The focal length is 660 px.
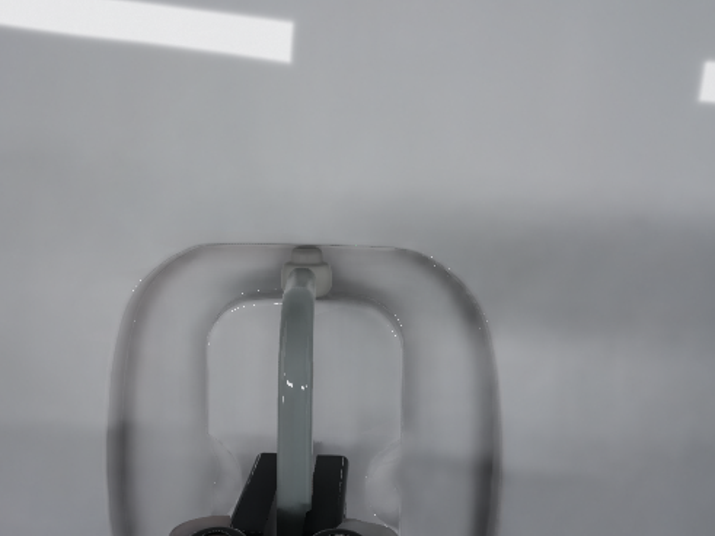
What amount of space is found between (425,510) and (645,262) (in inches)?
3.41

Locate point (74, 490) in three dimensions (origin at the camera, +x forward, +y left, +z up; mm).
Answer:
(173, 74, -58)

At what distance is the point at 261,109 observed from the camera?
0.506 feet

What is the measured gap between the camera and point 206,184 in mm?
158

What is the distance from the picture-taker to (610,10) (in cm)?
14.8

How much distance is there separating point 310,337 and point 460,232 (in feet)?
0.16

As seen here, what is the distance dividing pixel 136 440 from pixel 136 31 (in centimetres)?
10.5

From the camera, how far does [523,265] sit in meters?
0.16

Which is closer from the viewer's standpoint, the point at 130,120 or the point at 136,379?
the point at 130,120

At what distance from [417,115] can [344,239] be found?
1.33 inches

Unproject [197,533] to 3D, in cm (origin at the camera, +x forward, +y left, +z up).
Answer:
(11.6, 2.8, -4.6)

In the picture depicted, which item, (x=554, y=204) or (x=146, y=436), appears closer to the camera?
(x=554, y=204)

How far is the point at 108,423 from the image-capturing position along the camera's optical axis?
0.17 meters

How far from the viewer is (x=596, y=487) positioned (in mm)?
168

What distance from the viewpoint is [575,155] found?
0.15 meters

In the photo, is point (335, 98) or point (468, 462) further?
point (468, 462)

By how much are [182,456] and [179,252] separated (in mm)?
58

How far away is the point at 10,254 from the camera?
0.533 ft

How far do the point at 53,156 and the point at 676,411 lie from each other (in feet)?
0.54

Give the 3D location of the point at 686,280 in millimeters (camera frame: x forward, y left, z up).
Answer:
(158, -79, -3)

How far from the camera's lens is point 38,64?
0.505 ft
